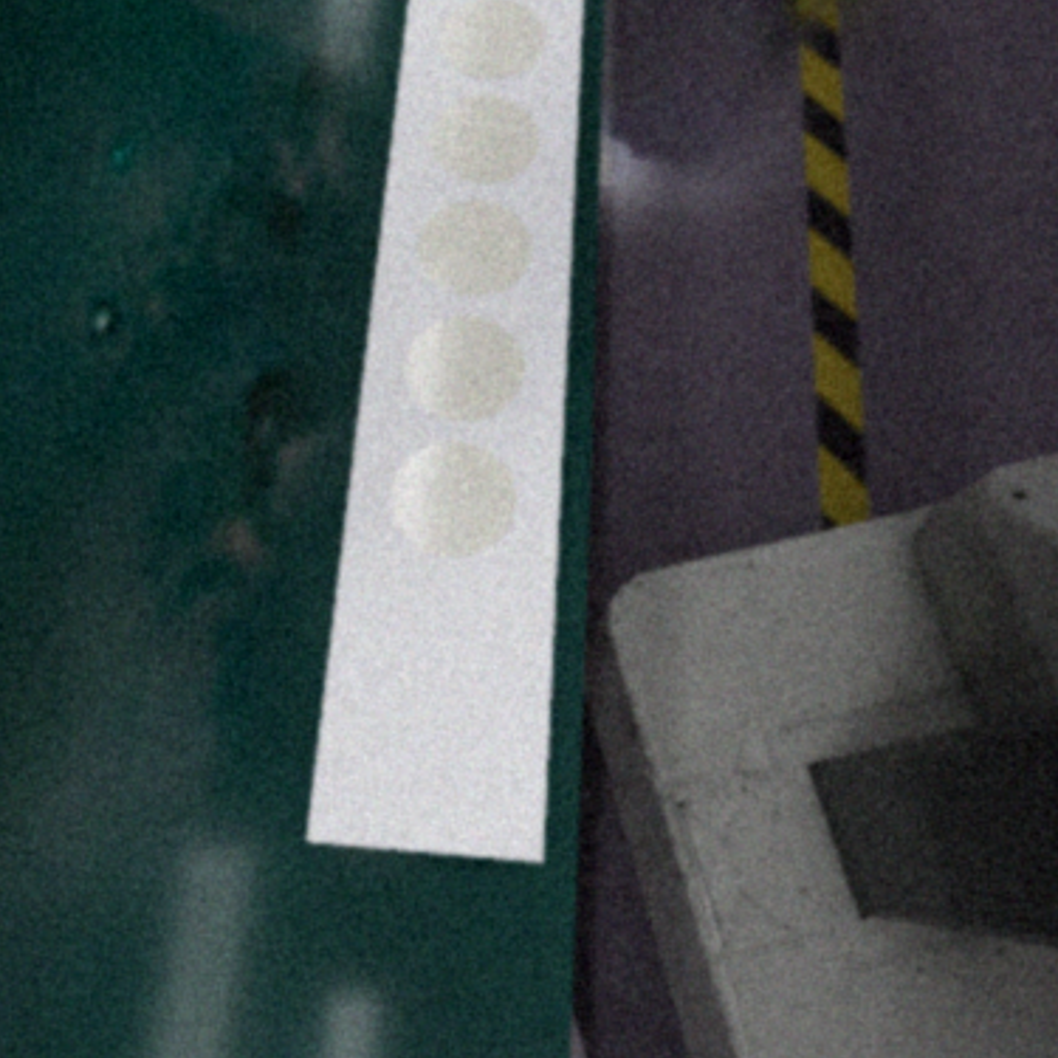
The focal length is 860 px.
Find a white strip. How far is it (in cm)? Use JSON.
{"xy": [489, 150], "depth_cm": 29.8}
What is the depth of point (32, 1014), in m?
0.226
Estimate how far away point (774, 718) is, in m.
0.715
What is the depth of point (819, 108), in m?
1.209
